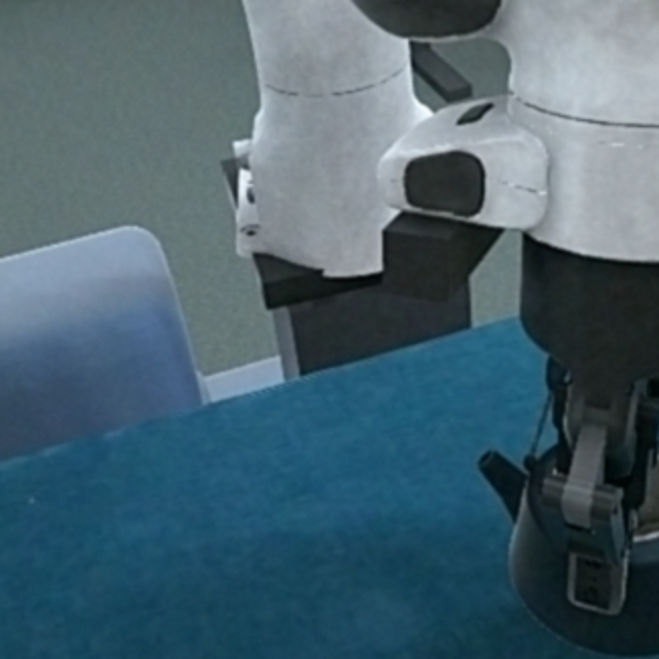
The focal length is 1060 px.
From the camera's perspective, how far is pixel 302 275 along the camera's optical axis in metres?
0.782

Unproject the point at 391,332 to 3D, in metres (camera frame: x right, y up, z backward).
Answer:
(0.047, -0.002, -0.821)

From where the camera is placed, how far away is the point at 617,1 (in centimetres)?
30.8

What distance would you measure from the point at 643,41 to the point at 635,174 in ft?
0.135

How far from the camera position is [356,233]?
0.768 metres

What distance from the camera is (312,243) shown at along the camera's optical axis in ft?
2.558

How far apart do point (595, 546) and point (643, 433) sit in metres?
0.048

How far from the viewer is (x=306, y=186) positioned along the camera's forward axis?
29.84 inches

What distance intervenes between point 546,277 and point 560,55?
81 mm

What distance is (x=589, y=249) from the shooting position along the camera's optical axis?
0.347 metres

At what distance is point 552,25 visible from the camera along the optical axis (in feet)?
1.078

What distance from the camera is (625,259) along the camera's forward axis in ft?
1.129

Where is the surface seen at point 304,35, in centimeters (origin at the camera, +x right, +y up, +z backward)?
(-1.6, 19.3, -68.5)

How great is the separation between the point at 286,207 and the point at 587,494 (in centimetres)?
44.6

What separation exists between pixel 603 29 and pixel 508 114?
2.21 inches

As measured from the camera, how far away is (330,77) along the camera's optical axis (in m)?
0.702

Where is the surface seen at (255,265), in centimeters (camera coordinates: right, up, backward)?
(-5.6, 4.8, -80.2)
